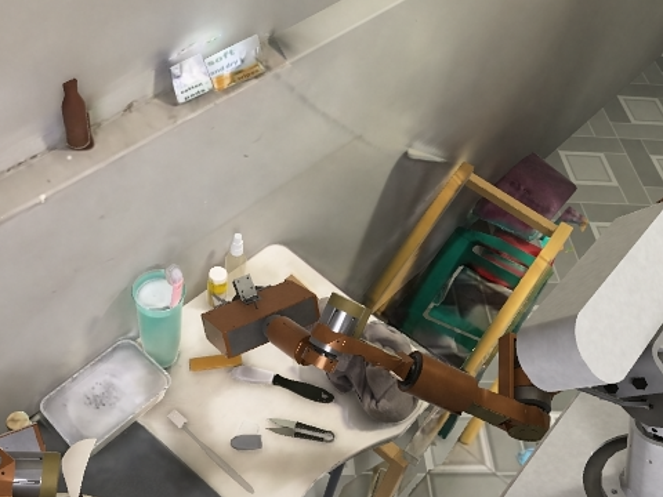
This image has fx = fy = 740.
The spot at (247, 134) appears at a camera distance of 1128 millimetres.
Of the spot at (551, 113) and the spot at (630, 228), the more remote from the camera is the spot at (551, 113).
The estimated depth of the spot at (312, 25) from the camera is 1174 millimetres.
Seen from the camera, of the spot at (540, 475) and the spot at (529, 141) the further one is the spot at (529, 141).
